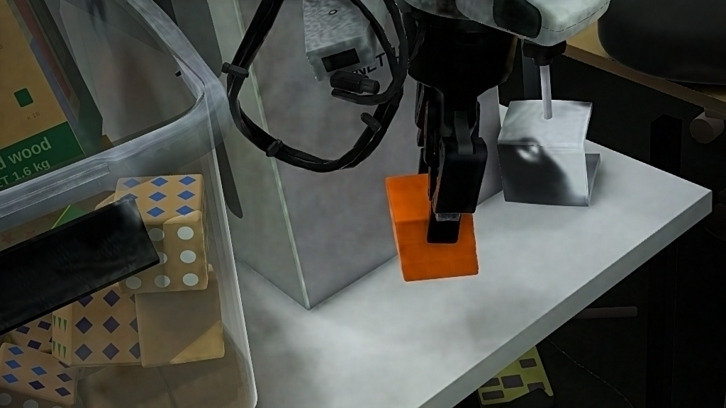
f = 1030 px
spatial distance the silver metal bracket at x=541, y=159 to the tan wooden block at x=210, y=339: 36 cm
the point at x=266, y=149 distance from the wooden puzzle cube at x=184, y=236: 8 cm
camera-to-wooden puzzle cube at x=184, y=236 distance: 64 cm
distance camera to the orange toy block at x=404, y=191: 75 cm
